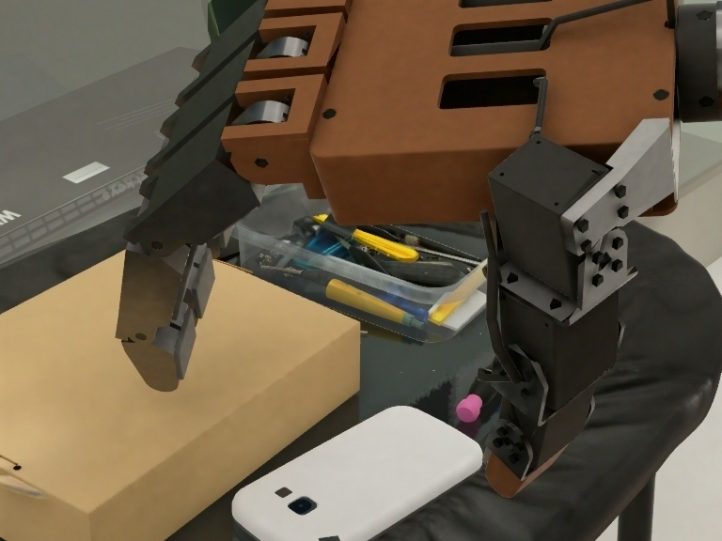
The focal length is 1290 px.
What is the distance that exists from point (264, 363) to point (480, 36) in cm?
22.0

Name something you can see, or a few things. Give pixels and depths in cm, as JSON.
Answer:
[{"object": "white back cover", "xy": [385, 467], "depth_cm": 62.5}, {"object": "small screwdriver", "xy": [479, 399], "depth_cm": 68.2}]

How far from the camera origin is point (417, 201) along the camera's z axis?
1.492 ft

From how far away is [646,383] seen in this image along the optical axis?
0.705 meters

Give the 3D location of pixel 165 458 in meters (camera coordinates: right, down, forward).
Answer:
(-0.087, 0.084, 0.575)

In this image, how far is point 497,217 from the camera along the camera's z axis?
419 millimetres

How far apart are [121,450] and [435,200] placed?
0.696 ft

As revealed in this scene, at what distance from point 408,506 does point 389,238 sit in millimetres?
273

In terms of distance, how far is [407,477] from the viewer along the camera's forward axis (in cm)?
61.8

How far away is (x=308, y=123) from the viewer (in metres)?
0.452

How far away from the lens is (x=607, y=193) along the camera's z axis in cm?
39.1

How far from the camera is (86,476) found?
563 mm

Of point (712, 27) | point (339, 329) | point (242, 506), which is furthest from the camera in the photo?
point (339, 329)

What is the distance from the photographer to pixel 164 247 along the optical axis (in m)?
0.508

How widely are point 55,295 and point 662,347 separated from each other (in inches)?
13.42

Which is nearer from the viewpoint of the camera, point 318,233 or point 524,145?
point 524,145

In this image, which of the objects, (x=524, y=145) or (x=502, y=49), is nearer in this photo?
(x=524, y=145)

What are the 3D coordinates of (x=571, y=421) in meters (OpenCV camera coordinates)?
(0.078, 0.056, 0.480)
